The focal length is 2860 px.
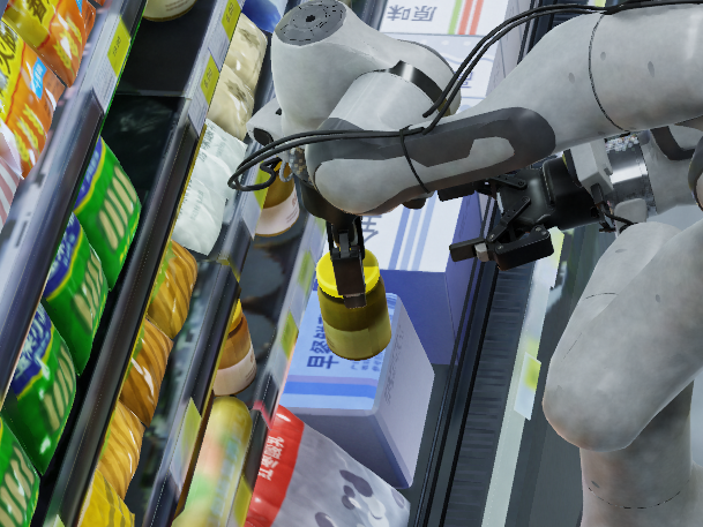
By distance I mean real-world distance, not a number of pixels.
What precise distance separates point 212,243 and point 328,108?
10.63 inches

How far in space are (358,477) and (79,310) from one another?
2.774 ft

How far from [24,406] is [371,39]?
1.721 ft

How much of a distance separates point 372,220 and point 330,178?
821mm

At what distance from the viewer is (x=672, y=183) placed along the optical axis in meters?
2.93

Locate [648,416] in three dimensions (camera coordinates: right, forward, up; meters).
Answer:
(0.273, 2.629, -0.141)

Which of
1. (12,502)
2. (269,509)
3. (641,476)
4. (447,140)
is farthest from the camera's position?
(269,509)

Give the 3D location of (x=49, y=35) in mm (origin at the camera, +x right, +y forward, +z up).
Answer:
(-252, 2378, 190)

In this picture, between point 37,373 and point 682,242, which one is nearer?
point 37,373

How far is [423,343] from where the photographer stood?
11.274 ft

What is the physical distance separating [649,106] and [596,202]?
0.40 metres

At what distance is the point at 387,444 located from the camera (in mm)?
3272

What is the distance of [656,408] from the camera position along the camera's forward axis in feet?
8.63

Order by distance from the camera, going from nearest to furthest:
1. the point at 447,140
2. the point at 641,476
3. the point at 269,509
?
the point at 447,140, the point at 641,476, the point at 269,509

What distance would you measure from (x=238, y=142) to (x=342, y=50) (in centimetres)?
35.8

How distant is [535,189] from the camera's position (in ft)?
9.74

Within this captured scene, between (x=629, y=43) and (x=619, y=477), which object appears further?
(x=619, y=477)

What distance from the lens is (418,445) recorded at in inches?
132.11

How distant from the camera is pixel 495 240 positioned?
2931mm

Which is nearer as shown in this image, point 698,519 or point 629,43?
point 629,43

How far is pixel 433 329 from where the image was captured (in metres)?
3.42

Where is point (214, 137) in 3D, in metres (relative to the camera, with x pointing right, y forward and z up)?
(-0.141, 2.941, 0.129)

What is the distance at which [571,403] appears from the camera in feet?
8.58
